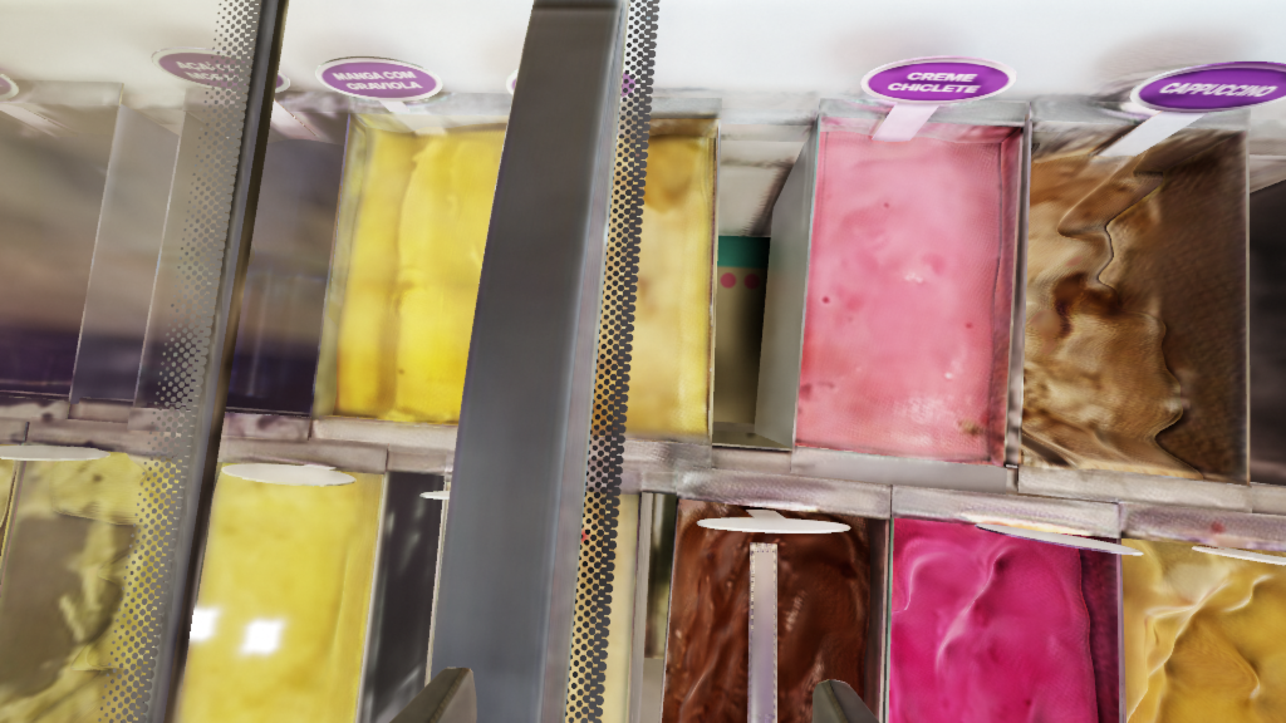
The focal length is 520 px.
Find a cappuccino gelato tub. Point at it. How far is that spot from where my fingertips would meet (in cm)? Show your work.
Where the fingertips would meet: at (642, 696), depth ~ 9.1 cm
Cappuccino gelato tub: at (1169, 374), depth ~ 32.6 cm
Ahead = object depth - fingertip depth = 32.6 - 9.1 = 23.5 cm
Right of the fingertips ~ 33.0 cm
Down from the fingertips ~ -5.0 cm
Distance = sqrt(ahead**2 + right**2 + down**2) = sqrt(23.5**2 + 33.0**2 + (-5.0)**2) = 40.8 cm
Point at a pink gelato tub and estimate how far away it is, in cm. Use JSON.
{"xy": [938, 196], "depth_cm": 31.6}
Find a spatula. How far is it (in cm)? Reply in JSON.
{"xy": [761, 580], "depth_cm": 31.0}
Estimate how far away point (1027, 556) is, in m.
0.313
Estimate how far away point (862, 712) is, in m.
0.080
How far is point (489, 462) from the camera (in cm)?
15.0
